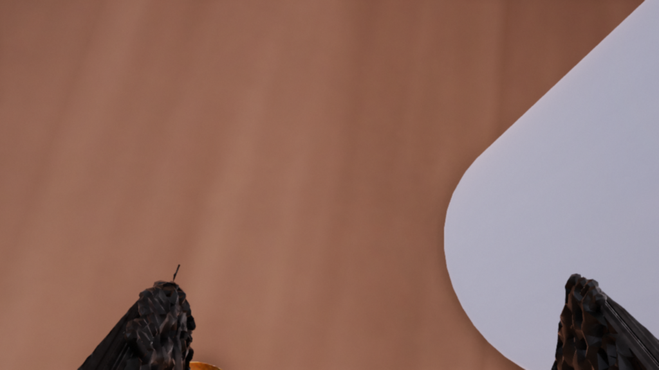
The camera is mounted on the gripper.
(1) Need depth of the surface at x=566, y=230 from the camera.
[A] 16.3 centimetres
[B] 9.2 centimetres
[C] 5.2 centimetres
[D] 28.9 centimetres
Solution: [A] 16.3 centimetres
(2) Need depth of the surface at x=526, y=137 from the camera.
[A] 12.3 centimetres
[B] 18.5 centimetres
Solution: [B] 18.5 centimetres
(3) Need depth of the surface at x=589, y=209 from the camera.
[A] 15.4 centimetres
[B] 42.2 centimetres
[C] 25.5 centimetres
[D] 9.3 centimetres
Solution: [A] 15.4 centimetres
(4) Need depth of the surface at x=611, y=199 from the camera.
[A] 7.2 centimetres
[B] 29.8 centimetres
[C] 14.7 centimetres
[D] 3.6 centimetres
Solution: [C] 14.7 centimetres
